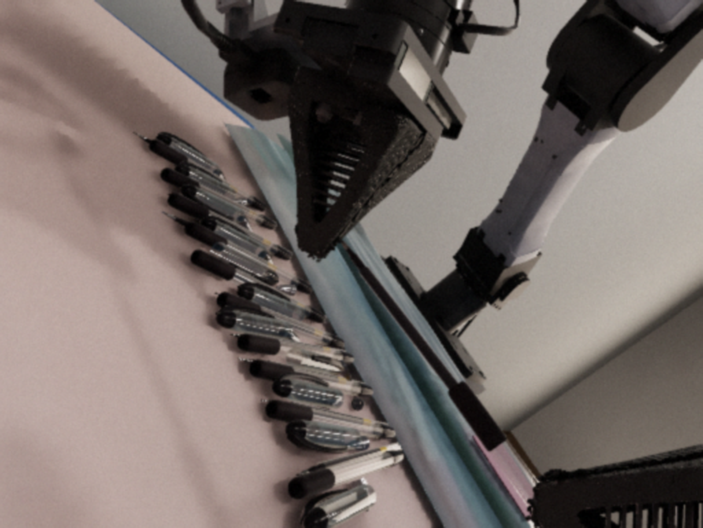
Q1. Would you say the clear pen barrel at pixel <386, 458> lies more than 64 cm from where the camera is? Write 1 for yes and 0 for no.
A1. 0

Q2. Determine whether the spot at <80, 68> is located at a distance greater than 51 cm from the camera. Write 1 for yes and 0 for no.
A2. 0

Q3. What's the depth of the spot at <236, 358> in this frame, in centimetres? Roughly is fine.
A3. 27 cm

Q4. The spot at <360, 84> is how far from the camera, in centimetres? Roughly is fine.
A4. 22 cm

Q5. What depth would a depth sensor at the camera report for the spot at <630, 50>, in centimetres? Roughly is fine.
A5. 41 cm

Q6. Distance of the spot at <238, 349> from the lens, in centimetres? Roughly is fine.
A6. 28 cm

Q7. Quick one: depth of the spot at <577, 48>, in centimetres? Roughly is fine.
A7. 44 cm

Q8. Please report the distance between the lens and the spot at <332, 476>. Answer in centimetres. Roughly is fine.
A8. 25 cm

